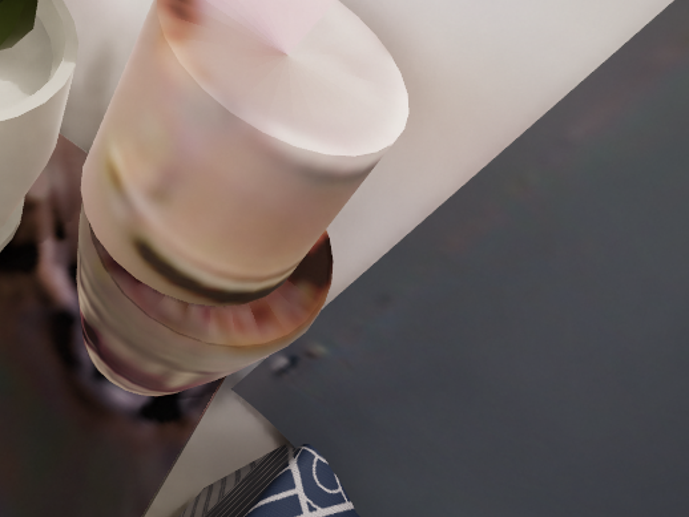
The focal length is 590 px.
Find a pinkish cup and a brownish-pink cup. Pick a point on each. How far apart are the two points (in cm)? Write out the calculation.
Pinkish cup: pixel (240, 204), depth ≈ 10.4 cm
Brownish-pink cup: pixel (160, 330), depth ≈ 12.4 cm
Offset across the image ≈ 3.1 cm
Depth offset = 12.4 - 10.4 = 2.0 cm
Straight-line distance = √(offset across the image² + depth offset²) = √(3.1² + 2.0²) = 3.7 cm
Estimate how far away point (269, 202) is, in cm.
10.4
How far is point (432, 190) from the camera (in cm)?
16.6
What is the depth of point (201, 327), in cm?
12.8
